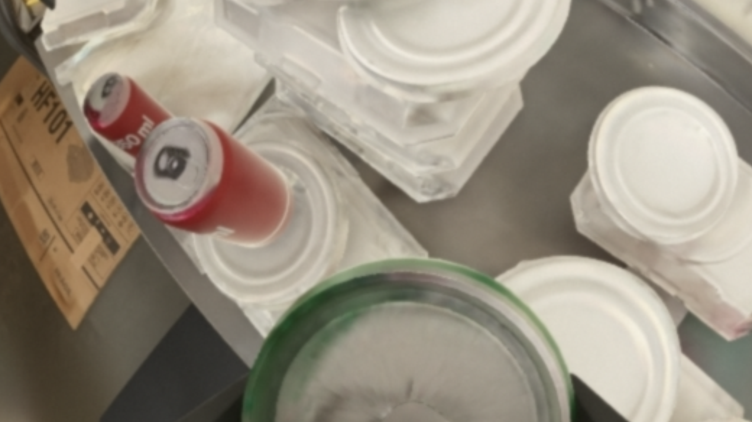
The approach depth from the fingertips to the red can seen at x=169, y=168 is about 0.140 metres.
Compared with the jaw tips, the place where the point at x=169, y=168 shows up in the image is higher.
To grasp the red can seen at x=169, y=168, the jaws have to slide left.
